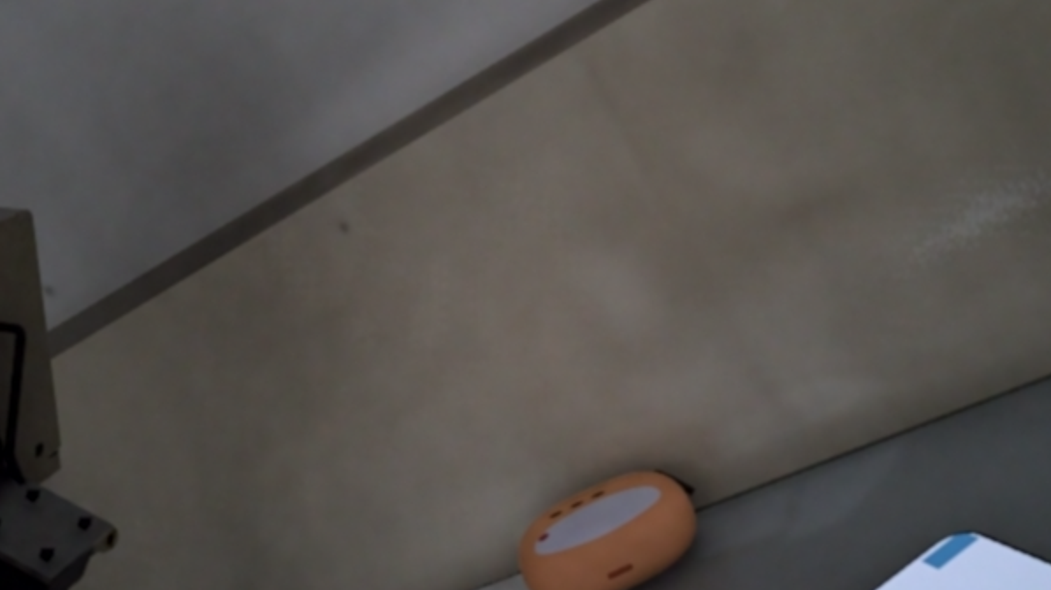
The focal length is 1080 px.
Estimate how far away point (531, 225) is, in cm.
41.5
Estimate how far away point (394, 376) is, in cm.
45.3
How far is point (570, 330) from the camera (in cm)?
42.5
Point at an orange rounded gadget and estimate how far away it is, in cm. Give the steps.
Position in the image: (635, 527)
Edges: (523, 580), (692, 496)
Size in pixels = √((692 - 523)² + (580 - 496)²) = 189 px
True size ≈ 6.9 cm
Distance from the camera = focal length · true size / size in pixels = 1080 · 6.9 / 189 = 39.4 cm
